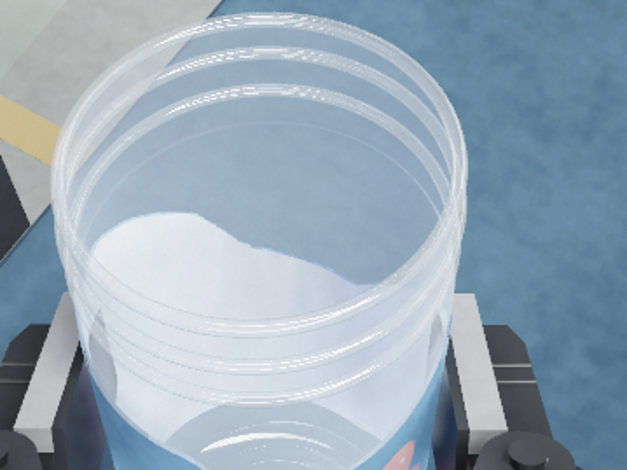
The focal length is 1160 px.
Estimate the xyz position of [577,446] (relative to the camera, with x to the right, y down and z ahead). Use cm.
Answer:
(6.8, 5.5, 30.2)

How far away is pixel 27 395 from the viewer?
0.160m

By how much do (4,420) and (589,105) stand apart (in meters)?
0.233

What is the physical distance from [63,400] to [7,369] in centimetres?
1.7

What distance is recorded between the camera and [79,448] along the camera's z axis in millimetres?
165

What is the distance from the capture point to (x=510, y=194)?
1.094 feet

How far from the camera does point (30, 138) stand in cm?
120.2

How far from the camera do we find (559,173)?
33.7 centimetres

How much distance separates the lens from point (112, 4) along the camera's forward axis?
1.281 meters

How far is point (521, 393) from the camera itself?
0.550 feet

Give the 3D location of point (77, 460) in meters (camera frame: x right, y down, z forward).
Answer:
(-0.033, 0.032, 0.164)

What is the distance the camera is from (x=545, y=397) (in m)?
0.307
